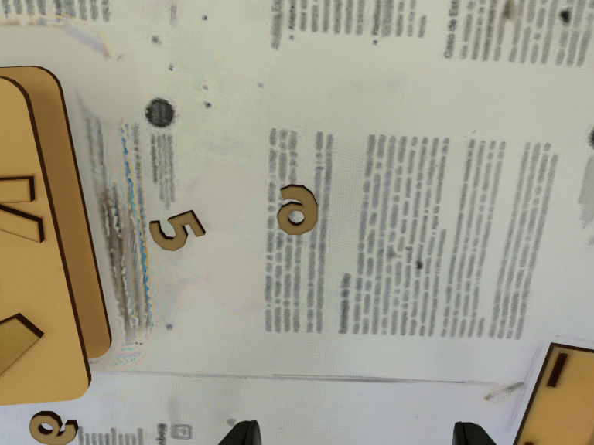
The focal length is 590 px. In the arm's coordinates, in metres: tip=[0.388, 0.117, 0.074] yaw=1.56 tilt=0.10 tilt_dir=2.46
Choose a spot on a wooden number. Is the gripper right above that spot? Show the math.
Wooden number: pixel (183, 217)
Spot straight below the gripper: (335, 220)
Gap right in the picture ≈ -0.049 m
Gap up in the picture ≈ 0.003 m
Picture right, in the arm's axes = (cos(yaw), sin(yaw)) = (cos(1.56), sin(1.56)) = (0.011, 1.000)
Picture up, in the arm's axes = (-sin(yaw), cos(yaw)) = (-1.000, 0.011)
Move = gap right × picture right + gap up × picture up = -0.049 × (0.011, 1.000) + 0.003 × (-1.000, 0.011) = (-0.004, -0.049) m
Target = tip + move = (0.388, 0.117) + (-0.004, -0.049) = (0.384, 0.068) m
Distance to move = √((-0.004)² + (-0.049)²) = 0.049 m
Lined up (within 0.02 m)? 0.049 ≥ 0.02, so no
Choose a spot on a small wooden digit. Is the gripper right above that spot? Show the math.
Small wooden digit: pixel (42, 433)
Spot straight below the gripper: (335, 220)
Gap right in the picture ≈ -0.110 m
Gap up in the picture ≈ -0.079 m
Picture right, in the arm's axes = (cos(yaw), sin(yaw)) = (cos(1.56), sin(1.56)) = (0.011, 1.000)
Picture up, in the arm's axes = (-sin(yaw), cos(yaw)) = (-1.000, 0.011)
Move = gap right × picture right + gap up × picture up = -0.110 × (0.011, 1.000) + (-0.079) × (-1.000, 0.011) = (0.078, -0.111) m
Target = tip + move = (0.388, 0.117) + (0.078, -0.111) = (0.466, 0.006) m
Distance to move = √(0.078² + (-0.111)²) = 0.136 m
Lined up (within 0.02 m)? 0.136 ≥ 0.02, so no
